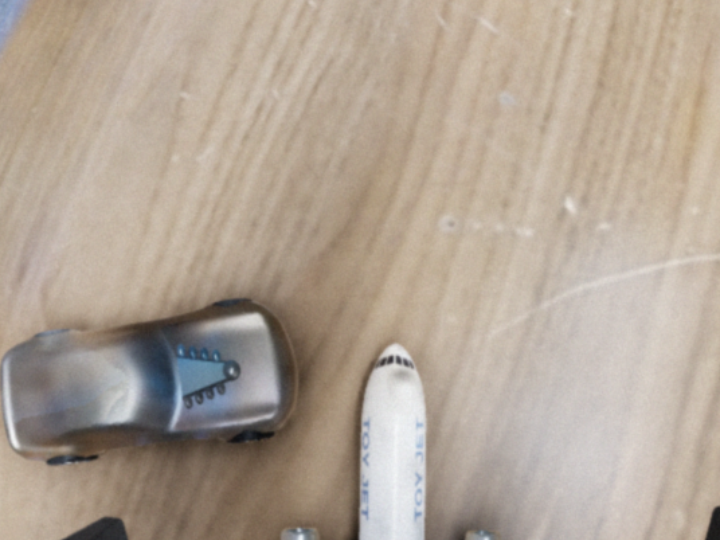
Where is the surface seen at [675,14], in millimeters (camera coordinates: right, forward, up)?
(107, 240, 88)

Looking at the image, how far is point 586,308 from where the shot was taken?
223 mm

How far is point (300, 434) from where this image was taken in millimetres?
223

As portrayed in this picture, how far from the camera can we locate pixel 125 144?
0.808 ft

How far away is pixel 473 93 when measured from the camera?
240mm

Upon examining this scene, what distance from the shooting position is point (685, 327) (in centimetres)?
21.9

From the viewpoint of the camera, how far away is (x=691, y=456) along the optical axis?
21.1cm

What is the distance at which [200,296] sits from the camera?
0.767 ft

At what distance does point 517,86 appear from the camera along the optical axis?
0.784 ft

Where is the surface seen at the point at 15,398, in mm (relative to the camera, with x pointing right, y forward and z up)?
(-102, 212, -38)

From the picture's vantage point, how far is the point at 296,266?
0.765ft

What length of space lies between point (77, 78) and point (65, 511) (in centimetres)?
14.4

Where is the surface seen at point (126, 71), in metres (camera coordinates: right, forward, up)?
(-0.081, 0.252, 0.067)

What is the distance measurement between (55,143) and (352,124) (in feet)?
0.335
